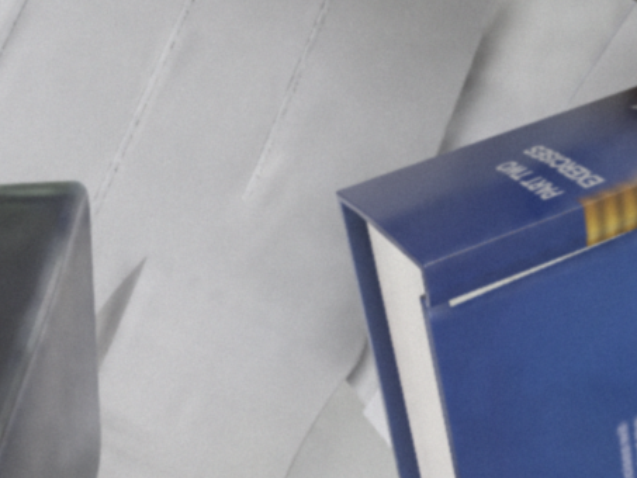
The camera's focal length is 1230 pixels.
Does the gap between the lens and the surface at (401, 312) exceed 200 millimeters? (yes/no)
Yes
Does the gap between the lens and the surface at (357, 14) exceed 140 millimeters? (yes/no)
Yes
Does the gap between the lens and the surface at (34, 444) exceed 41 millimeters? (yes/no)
Yes
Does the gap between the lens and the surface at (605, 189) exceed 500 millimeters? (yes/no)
No
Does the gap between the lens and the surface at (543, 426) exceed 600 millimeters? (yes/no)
No
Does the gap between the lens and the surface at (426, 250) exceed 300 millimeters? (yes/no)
No
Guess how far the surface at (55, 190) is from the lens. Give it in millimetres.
77 millimeters, roughly.
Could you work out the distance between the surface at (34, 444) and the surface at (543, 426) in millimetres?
Just about 198 millimeters.
